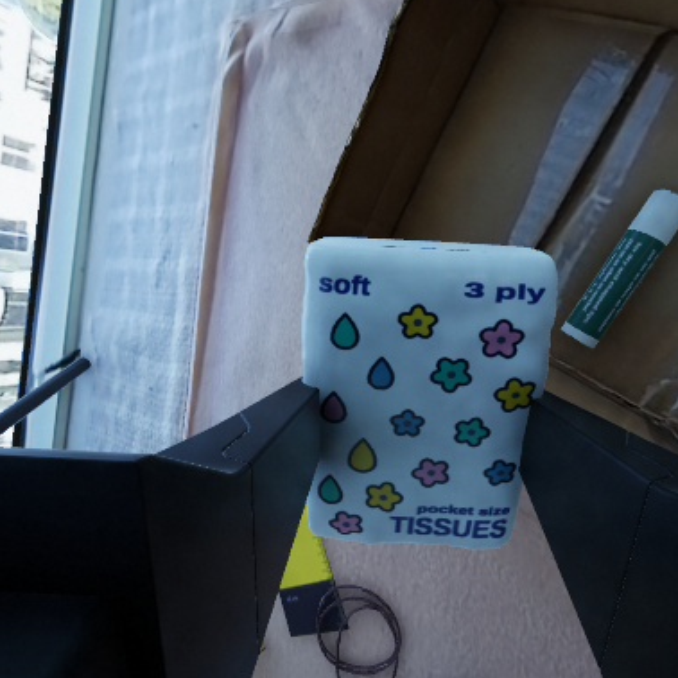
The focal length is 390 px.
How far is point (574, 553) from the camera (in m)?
0.07
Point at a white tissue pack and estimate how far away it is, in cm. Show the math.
Position in the image: (395, 425)
Endpoints: (317, 387), (532, 399)
Span in the image = √((532 − 317)² + (399 − 387)²) = 215 px
Actual span ≈ 4.9 cm
Distance from the camera = focal length × actual span / span in the image = 390 × 4.9 / 215 = 8.9 cm
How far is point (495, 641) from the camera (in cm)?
20.3
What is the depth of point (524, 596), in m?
0.20
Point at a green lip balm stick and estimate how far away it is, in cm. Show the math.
Position in the image: (591, 325)
Endpoints: (575, 340), (648, 235)
Span in the image = √((648 − 575)² + (340 − 235)²) = 128 px
Actual span ≈ 5.3 cm
Distance from the camera = focal length × actual span / span in the image = 390 × 5.3 / 128 = 16.1 cm
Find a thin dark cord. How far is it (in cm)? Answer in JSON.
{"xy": [395, 659], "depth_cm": 22.5}
